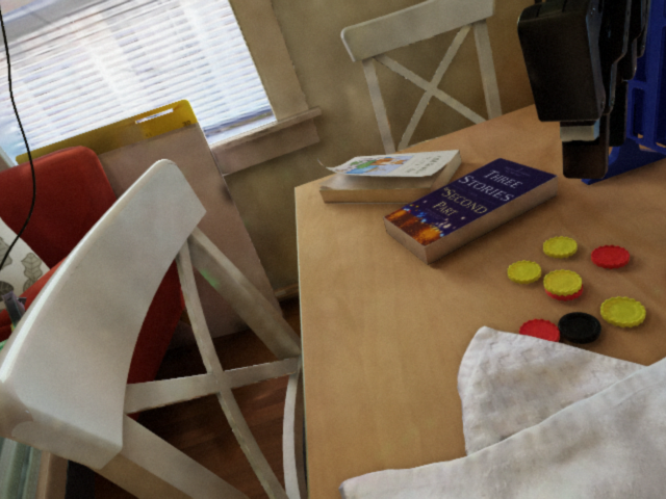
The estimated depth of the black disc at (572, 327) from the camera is 35.8 centimeters.
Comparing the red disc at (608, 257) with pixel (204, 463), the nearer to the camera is the red disc at (608, 257).
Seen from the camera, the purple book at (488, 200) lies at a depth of 51.5 centimeters.
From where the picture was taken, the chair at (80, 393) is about 31.2 centimeters away.
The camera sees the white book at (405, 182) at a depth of 62.8 centimeters.
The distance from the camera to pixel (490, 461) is 29.2 centimeters.
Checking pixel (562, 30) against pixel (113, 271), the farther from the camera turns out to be pixel (113, 271).
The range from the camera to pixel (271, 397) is 140.7 centimeters.
